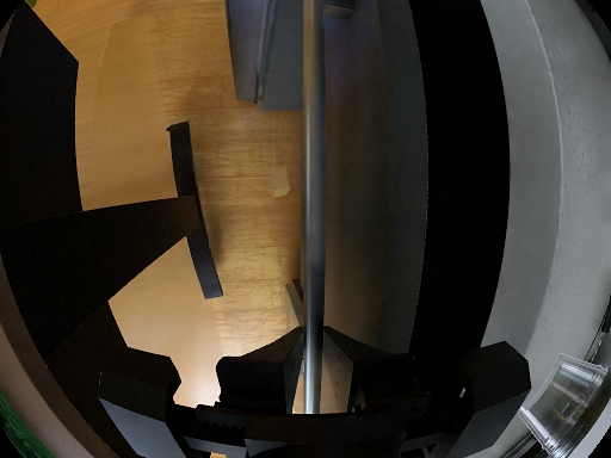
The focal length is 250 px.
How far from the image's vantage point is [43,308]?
10.7 cm

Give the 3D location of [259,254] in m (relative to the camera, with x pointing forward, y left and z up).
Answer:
(0.966, 0.180, -0.100)

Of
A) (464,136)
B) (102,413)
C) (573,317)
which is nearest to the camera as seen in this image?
(573,317)

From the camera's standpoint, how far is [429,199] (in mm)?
270

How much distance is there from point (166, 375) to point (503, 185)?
0.439 m

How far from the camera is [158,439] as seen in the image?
6.1cm

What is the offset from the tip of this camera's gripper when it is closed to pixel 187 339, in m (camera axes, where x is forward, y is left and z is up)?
(0.801, 0.532, -0.425)

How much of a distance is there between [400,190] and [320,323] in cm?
9.0

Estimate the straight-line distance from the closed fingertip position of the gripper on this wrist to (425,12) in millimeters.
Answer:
417

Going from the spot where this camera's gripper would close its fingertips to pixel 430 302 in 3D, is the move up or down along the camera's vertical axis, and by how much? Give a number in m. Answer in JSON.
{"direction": "down", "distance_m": 0.028}

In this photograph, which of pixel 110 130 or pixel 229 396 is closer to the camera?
pixel 229 396

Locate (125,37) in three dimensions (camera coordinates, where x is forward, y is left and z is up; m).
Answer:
(0.675, 0.801, 0.855)

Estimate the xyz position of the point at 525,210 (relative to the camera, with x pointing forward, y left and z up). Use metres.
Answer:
(0.105, -0.127, 0.011)

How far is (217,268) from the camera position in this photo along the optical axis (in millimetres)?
942

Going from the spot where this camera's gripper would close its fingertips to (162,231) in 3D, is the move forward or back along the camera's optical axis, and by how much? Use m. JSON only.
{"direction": "forward", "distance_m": 0.262}

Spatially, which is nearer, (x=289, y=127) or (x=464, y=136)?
(x=464, y=136)

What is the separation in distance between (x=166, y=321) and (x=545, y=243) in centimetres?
118.6

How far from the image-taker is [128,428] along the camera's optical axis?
6.1 cm

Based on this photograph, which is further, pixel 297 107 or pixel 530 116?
pixel 297 107

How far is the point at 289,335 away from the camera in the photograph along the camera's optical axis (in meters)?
0.132

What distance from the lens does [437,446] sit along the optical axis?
7.3cm

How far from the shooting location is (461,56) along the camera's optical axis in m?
0.252

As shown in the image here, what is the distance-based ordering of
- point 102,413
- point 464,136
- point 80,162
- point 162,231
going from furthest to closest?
point 80,162, point 162,231, point 464,136, point 102,413

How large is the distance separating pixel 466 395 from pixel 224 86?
3.438 ft

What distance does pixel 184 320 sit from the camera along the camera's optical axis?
37.21 inches

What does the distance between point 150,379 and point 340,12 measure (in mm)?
220

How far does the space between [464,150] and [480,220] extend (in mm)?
100
